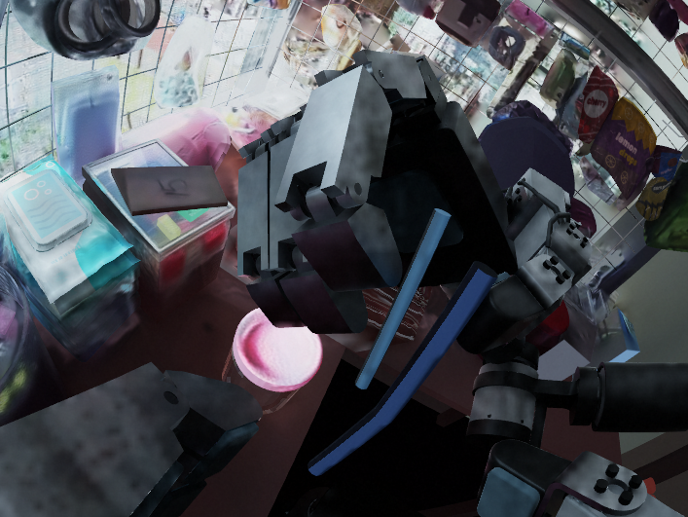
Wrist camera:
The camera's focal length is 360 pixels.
If I drew a straight line from the teal wipes pack located at 46,227 to the rectangular card located at 156,198, how long would it be in centimetres? Answer: 11
checking depth order, the teal wipes pack located at 46,227 or the long blue strip located at 455,307 nearer the camera? Answer: long blue strip
How much distance separates the camera from the rectangular card located at 156,198 in centimetres? Answer: 31
Tell me how far into the scene point 256,256 sits, measured from the camera. Give it in centimetres. Answer: 18
Estimate how far from the lens point 408,243 is. Give it in centimetres. Answer: 24
